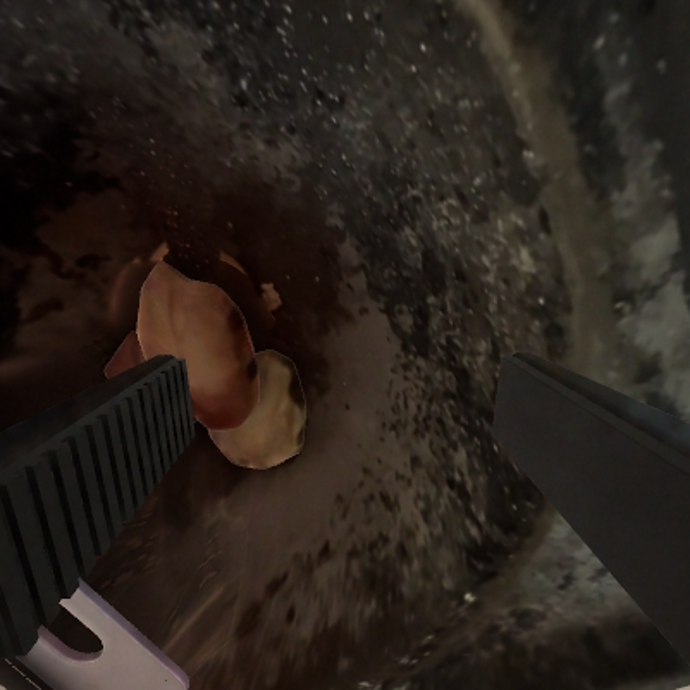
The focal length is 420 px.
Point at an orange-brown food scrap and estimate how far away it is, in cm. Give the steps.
Position in the image: (219, 343)
Opposite edges: (146, 279), (256, 409)
Apparent size = sqrt((256 - 146)**2 + (409 - 279)**2) = 170 px
Real size ~ 12.5 cm
Depth = focal length * real size / apparent size = 420 * 12.5 / 170 = 30.9 cm
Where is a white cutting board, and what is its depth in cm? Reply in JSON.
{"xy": [107, 675], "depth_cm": 23.3}
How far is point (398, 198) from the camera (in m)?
0.22
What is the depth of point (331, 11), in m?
0.16
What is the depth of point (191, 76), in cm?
22.3
